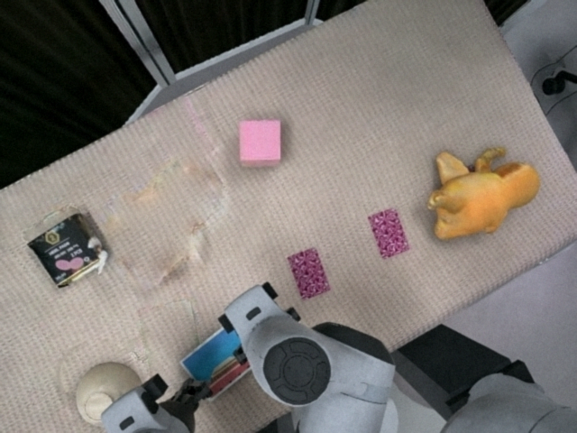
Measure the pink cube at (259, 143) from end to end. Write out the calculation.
Actual size: about 7.0 cm
Endpoints: (239, 143), (280, 143)
Size in the image = 280 - 239 = 41 px
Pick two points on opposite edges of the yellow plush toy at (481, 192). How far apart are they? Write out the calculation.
Actual size: about 19.7 cm
Endpoints: (429, 197), (539, 187)
Size in the image = sqrt((539 - 429)^2 + (197 - 187)^2) = 110 px
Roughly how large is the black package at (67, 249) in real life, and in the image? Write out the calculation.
Actual size: about 10.4 cm
Endpoints: (53, 227), (84, 275)
Size in the image = sqrt((84 - 53)^2 + (275 - 227)^2) = 57 px
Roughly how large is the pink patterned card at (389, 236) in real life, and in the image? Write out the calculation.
Actual size: about 8.7 cm
Endpoints: (381, 212), (396, 254)
Size in the image = sqrt((396 - 381)^2 + (254 - 212)^2) = 45 px
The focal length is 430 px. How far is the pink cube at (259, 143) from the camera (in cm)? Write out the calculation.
Distance = focal length * actual size / size in the image = 430 * 7.0 / 41 = 73.4 cm
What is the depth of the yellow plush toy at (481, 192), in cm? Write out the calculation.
Distance = focal length * actual size / size in the image = 430 * 19.7 / 110 = 77.0 cm
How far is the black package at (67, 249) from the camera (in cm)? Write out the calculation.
Distance = focal length * actual size / size in the image = 430 * 10.4 / 57 = 78.5 cm
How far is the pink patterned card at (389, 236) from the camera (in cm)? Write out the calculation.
Distance = focal length * actual size / size in the image = 430 * 8.7 / 45 = 83.1 cm
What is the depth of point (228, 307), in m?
0.602
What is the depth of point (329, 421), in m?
0.491
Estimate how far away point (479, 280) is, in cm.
84.5
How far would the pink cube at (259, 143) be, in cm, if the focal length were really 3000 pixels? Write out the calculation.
Distance = focal length * actual size / size in the image = 3000 * 7.0 / 41 = 512.2 cm
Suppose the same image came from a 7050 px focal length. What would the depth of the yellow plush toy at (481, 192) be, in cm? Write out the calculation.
Distance = focal length * actual size / size in the image = 7050 * 19.7 / 110 = 1262.6 cm
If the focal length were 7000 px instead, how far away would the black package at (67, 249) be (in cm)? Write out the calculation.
Distance = focal length * actual size / size in the image = 7000 * 10.4 / 57 = 1277.2 cm
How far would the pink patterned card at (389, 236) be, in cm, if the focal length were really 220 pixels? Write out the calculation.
Distance = focal length * actual size / size in the image = 220 * 8.7 / 45 = 42.5 cm
